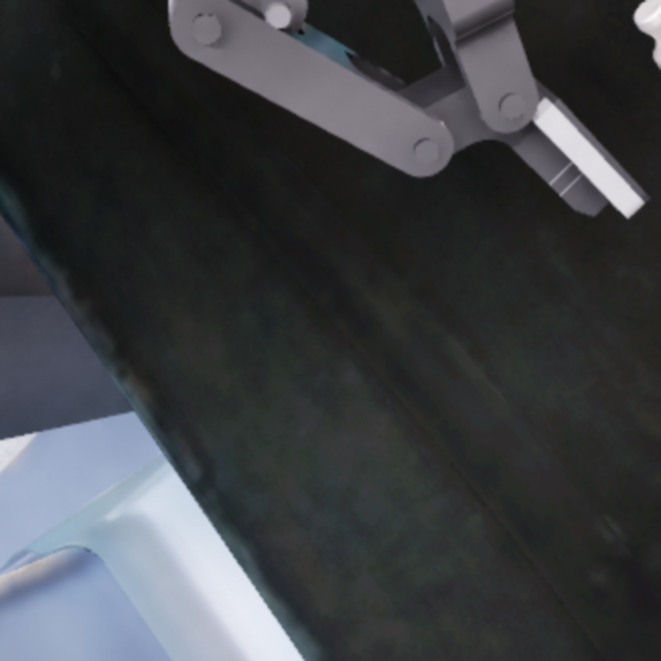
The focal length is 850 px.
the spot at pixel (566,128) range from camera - 17 cm
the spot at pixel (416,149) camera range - 16 cm
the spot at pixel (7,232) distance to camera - 47 cm
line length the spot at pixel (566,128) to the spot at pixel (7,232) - 38 cm
